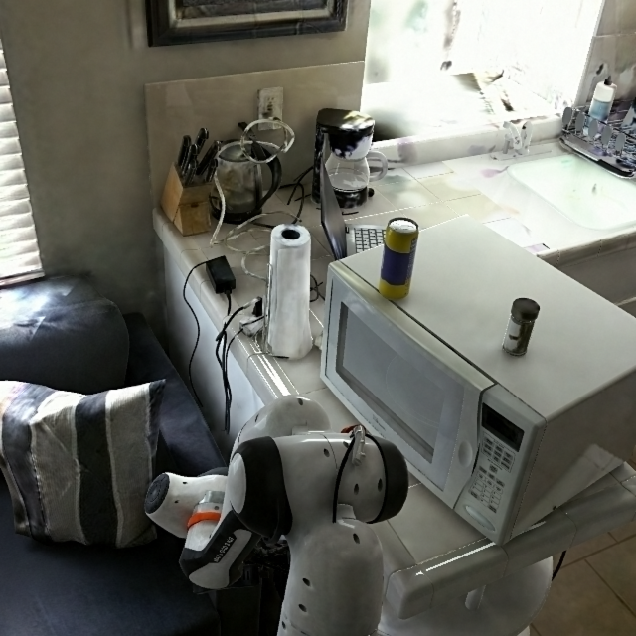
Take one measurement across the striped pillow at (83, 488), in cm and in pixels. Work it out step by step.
Physical size ≈ 36.4 cm
Opposite edges: (83, 394), (83, 543)
Size in pixels = 543 - 394 = 149 px
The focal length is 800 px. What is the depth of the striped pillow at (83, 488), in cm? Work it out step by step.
Distance from the camera = focal length · physical size / size in pixels = 800 · 36.4 / 149 = 195.4 cm
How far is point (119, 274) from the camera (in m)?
2.353
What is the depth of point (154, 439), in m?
1.873
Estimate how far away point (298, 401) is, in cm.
102.1
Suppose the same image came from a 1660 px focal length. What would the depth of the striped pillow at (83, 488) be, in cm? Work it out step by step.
Distance from the camera = focal length · physical size / size in pixels = 1660 · 36.4 / 149 = 405.5 cm
